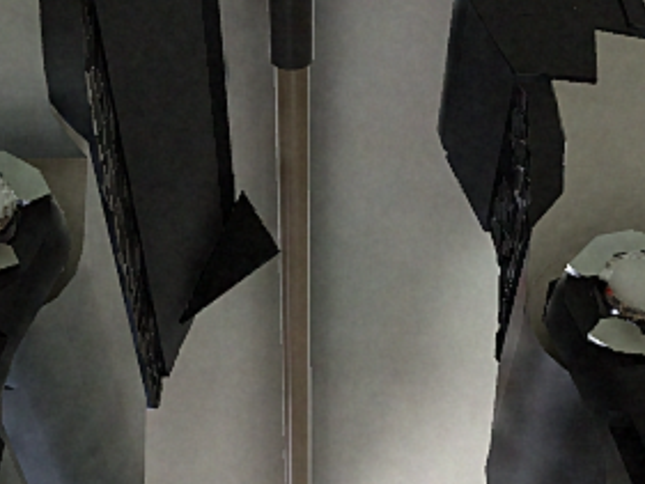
Query: Which is farther away in this picture, pixel (251,427) or pixel (109,102)?
Result: pixel (251,427)
Query: how far past pixel (21,235) is pixel (322,361), depth-wise
In cm, please. Just the number.
Result: 12.7
Query: Which is at a greater distance from the camera, pixel (591,216) or pixel (267,338)?
Result: pixel (267,338)
Query: how far is pixel (251,427) from pixel (308,345) in real life
In cm, please. Just the number.
Result: 2.5
Query: camera to pixel (308,345) distance pls
In cm, please. Just the number.
Result: 19.9
